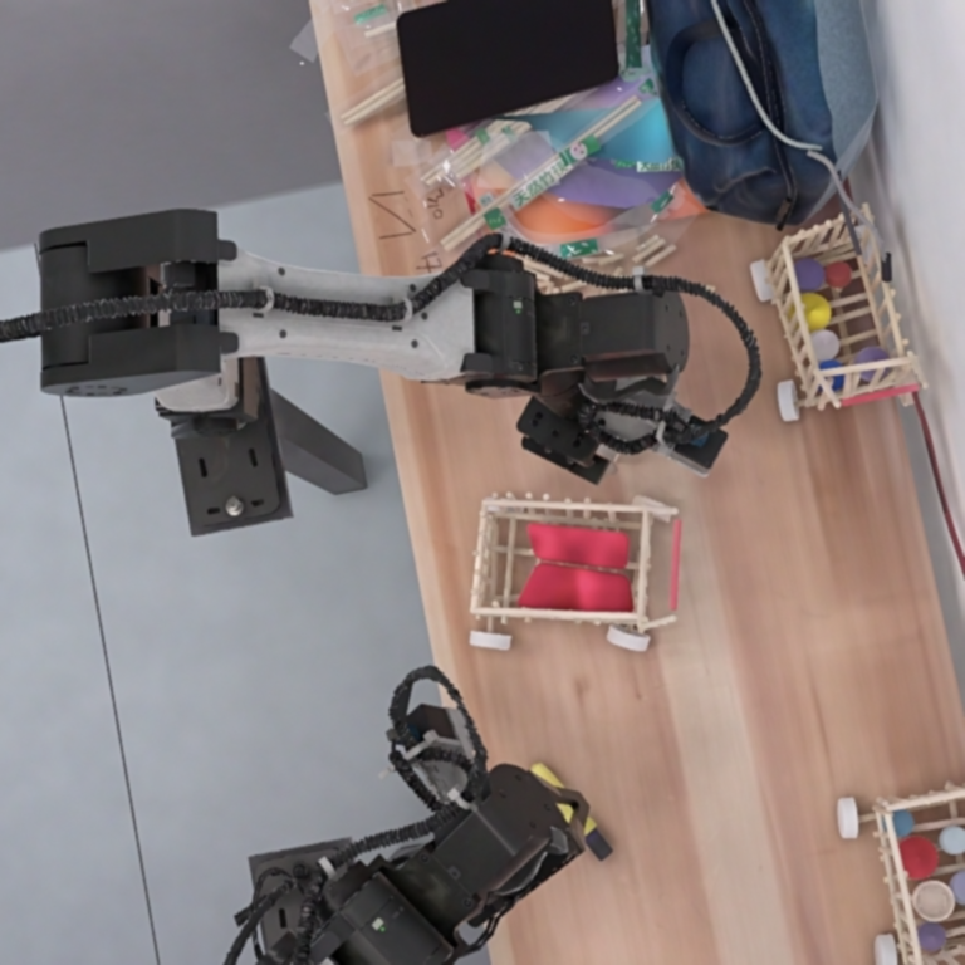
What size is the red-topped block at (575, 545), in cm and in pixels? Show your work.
Real span ≈ 7.2 cm
Endpoints: (530, 541), (627, 551)
Apparent span = √((627 − 530)² + (551 − 541)²) = 98 px
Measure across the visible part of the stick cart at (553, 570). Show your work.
Real span ≈ 12.9 cm
Endpoints: (475, 570), (646, 572)
Apparent span = √((646 − 475)² + (572 − 570)²) = 171 px
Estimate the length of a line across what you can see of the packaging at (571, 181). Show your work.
Real span ≈ 17.3 cm
Endpoints: (481, 140), (683, 232)
Apparent span = √((683 − 481)² + (232 − 140)²) = 222 px
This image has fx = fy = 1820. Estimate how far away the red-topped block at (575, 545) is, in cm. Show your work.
Distance = focal length × real span ÷ apparent span = 1820 × 7.2 ÷ 98 = 133.7 cm
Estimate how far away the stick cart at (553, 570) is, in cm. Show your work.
Distance = focal length × real span ÷ apparent span = 1820 × 12.9 ÷ 171 = 137.3 cm
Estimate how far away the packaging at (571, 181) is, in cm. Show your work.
Distance = focal length × real span ÷ apparent span = 1820 × 17.3 ÷ 222 = 141.8 cm
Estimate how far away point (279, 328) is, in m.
1.031
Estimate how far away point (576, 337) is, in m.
1.167
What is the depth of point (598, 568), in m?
1.375
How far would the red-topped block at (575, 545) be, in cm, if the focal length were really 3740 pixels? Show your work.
Distance = focal length × real span ÷ apparent span = 3740 × 7.2 ÷ 98 = 274.8 cm
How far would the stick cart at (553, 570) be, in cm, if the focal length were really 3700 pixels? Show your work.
Distance = focal length × real span ÷ apparent span = 3700 × 12.9 ÷ 171 = 279.1 cm
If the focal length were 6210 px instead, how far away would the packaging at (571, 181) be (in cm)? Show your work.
Distance = focal length × real span ÷ apparent span = 6210 × 17.3 ÷ 222 = 483.9 cm
